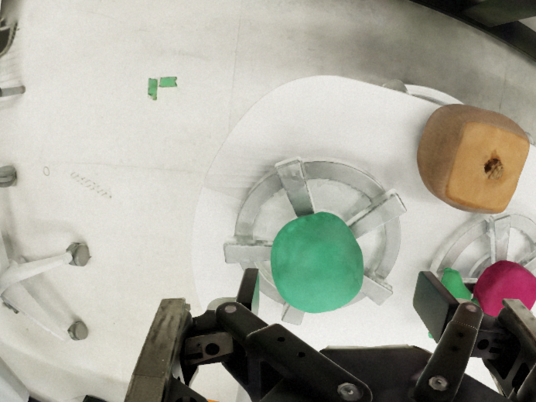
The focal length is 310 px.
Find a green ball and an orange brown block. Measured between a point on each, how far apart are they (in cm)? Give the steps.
Green ball: pixel (302, 246), depth ≈ 18.0 cm
Orange brown block: pixel (479, 158), depth ≈ 15.4 cm
Gap across the image ≈ 11.9 cm
Depth gap = 18.0 - 15.4 = 2.6 cm
Straight-line distance = √(gap across the image² + depth gap²) = √(11.9² + 2.6²) = 12.2 cm
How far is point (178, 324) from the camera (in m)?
0.10
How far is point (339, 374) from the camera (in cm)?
7.7
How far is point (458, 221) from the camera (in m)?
0.23
